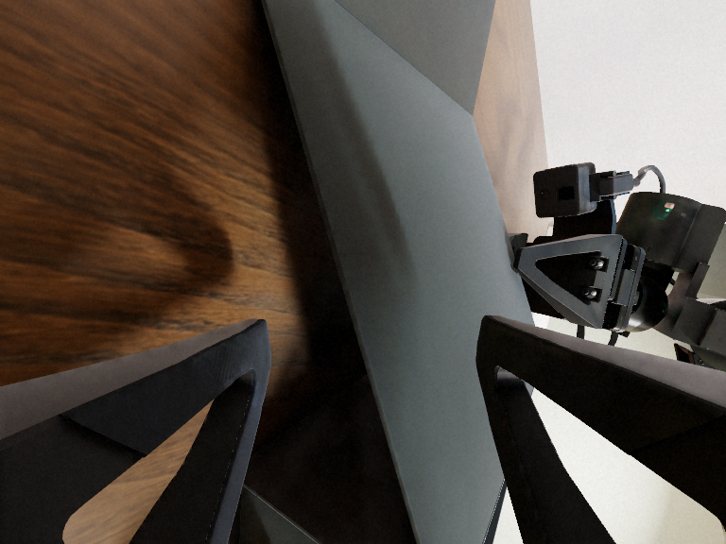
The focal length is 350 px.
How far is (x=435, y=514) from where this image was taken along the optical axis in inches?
3.50

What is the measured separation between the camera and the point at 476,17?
0.702ft

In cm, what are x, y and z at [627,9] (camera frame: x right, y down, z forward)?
(28.6, -28.4, 37.3)

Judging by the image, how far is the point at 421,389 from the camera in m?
0.098

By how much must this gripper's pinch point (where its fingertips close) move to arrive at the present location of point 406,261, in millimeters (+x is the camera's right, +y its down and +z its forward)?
(11, -21, 19)

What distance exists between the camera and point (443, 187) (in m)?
0.159

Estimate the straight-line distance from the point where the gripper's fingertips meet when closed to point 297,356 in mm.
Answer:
61

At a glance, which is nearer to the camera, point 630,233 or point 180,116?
point 180,116

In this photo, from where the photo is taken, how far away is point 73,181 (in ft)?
0.228

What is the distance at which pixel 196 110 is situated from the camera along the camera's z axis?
0.284ft

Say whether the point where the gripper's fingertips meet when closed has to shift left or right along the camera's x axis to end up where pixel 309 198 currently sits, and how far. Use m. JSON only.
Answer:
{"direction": "left", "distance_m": 0.023}

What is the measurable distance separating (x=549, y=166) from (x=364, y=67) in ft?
2.777

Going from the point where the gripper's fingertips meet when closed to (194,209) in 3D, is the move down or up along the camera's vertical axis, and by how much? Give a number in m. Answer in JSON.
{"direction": "up", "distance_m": 0.034}

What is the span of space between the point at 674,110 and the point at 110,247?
721 mm

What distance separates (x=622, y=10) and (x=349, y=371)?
1.591 ft

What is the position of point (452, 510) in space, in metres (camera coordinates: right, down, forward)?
(0.025, 0.066, 0.096)

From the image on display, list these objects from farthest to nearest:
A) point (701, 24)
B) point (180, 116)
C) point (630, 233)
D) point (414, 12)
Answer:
point (701, 24), point (630, 233), point (414, 12), point (180, 116)

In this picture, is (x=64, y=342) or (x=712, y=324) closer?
(x=64, y=342)

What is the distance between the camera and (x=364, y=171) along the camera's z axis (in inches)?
4.05

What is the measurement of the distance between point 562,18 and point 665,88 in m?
0.200

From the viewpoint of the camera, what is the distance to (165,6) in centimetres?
7.6

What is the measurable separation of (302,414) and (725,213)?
0.369 m

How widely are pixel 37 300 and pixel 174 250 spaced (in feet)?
0.094

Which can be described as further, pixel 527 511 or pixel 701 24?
pixel 701 24

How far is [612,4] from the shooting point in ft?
1.217

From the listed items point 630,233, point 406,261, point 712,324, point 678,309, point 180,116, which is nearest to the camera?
point 180,116

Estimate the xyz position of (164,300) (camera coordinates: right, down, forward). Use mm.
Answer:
(-52, 8, 90)
